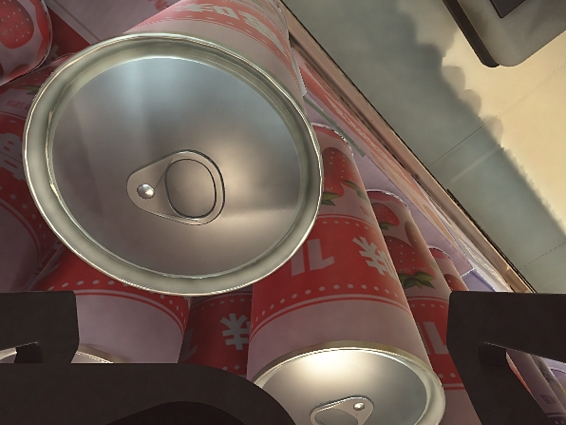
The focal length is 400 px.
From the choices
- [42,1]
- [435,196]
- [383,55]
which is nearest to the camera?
[42,1]

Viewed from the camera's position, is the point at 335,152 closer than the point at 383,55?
Yes

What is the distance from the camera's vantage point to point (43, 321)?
0.268 ft

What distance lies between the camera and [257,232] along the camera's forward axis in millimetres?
121

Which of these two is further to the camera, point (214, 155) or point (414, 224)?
point (414, 224)

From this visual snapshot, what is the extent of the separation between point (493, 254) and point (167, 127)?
67.8cm

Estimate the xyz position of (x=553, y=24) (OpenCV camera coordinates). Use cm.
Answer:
(61.3, -42.8, 92.5)

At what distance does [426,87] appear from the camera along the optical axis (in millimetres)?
1187

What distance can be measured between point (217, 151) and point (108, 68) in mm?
32

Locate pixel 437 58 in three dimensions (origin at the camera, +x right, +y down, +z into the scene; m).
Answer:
(0.436, -0.436, 1.145)

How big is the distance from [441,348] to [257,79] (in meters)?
0.179

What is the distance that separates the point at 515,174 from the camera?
1345 millimetres

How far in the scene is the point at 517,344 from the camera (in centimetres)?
7.2

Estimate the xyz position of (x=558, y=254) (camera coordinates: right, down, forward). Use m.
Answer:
(1.011, 0.152, 1.521)

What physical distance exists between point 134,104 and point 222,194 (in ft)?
0.105

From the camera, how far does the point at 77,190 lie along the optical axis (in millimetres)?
111

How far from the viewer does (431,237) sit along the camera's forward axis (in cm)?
39.1

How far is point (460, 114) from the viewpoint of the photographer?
123.3cm

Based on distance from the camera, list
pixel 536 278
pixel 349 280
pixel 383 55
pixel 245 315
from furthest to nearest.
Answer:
pixel 536 278 > pixel 383 55 > pixel 245 315 > pixel 349 280

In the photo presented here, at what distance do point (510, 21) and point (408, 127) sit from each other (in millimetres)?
394

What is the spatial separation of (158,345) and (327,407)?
0.240 feet

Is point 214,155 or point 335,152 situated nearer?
point 214,155

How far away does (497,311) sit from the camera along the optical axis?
78mm
